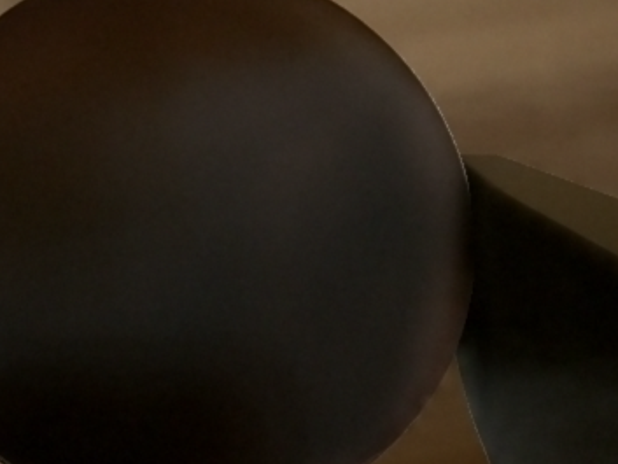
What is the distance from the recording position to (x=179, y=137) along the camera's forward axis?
0.331 feet

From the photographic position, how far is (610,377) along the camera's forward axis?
8.4cm

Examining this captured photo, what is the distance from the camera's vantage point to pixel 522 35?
299mm

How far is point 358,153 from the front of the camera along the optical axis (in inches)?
4.05

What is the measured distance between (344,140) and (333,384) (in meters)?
0.018

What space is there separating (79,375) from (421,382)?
24 mm

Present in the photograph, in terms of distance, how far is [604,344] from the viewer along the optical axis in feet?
0.275

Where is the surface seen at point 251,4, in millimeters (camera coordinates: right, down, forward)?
(-4, -18, 105)

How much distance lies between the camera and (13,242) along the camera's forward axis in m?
0.097

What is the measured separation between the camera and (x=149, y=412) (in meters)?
0.096

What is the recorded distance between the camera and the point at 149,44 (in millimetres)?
102

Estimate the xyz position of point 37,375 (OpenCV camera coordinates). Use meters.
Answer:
(-0.019, 0.010, 0.095)

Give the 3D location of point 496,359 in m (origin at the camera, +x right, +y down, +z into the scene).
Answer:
(0.013, 0.009, 0.099)

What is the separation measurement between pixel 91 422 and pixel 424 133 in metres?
0.033

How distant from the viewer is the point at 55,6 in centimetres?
10.2
